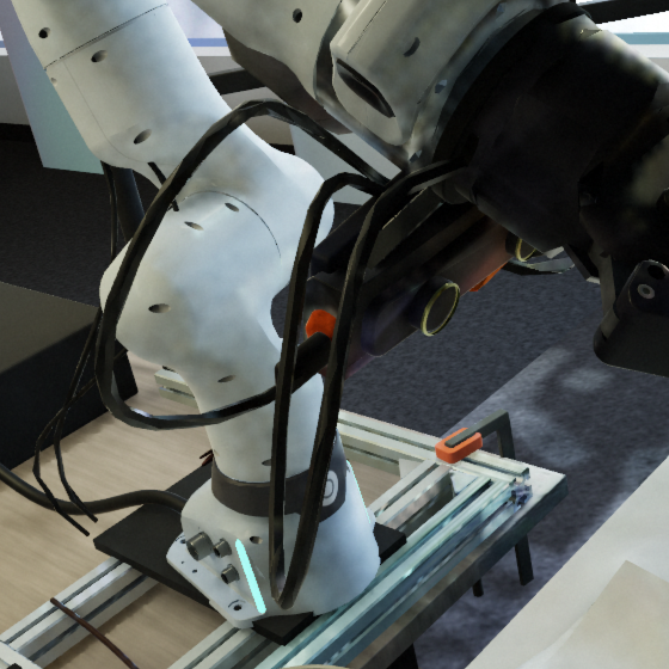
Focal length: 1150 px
Depth to point (485, 503), please. In millimetres, please.
1154 millimeters

In terms of depth, which comes first from the camera: point (22, 579) or point (493, 611)?
Point (22, 579)

Depth to point (419, 274), please. In millimetres, please.
436 millimeters

point (36, 568) further from lens than point (155, 657)
Yes

